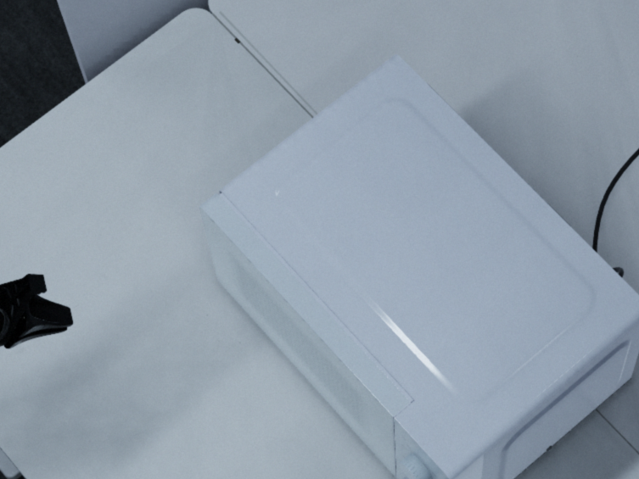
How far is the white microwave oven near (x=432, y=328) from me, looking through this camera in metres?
The range from the camera to the white microwave oven near (x=432, y=328) is 2.18 m.
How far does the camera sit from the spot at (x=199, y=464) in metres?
The z-distance from the camera to the spot at (x=199, y=464) is 2.39 m.
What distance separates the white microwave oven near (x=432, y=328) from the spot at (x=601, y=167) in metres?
The estimated distance from the spot at (x=601, y=167) to the white microwave oven near (x=432, y=328) is 0.47 m.
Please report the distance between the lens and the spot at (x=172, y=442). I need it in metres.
The scene depth at the spot at (x=172, y=442) is 2.41 m.
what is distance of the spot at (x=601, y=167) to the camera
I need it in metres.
The spot at (x=601, y=167) sits 2.53 m from the camera.
